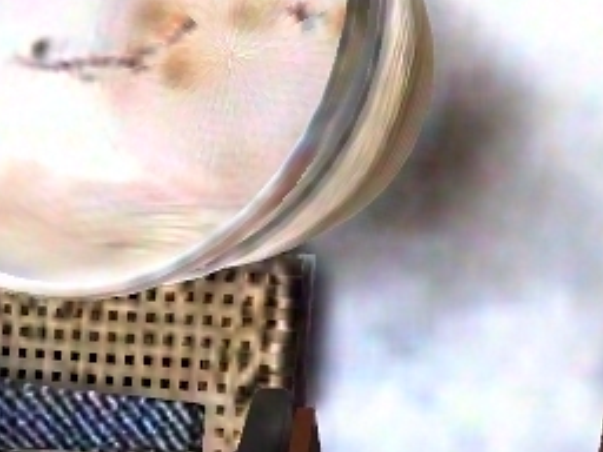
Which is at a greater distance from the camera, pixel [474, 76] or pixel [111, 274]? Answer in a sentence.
Pixel [474, 76] is more distant.
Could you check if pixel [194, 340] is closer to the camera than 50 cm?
Yes.
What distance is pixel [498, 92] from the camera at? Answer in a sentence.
It's about 31.6 cm away.
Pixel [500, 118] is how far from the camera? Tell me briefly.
About 31.5 cm.
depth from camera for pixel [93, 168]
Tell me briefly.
Maybe 32.3 cm.
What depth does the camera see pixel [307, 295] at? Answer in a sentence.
It's roughly 33.4 cm from the lens.
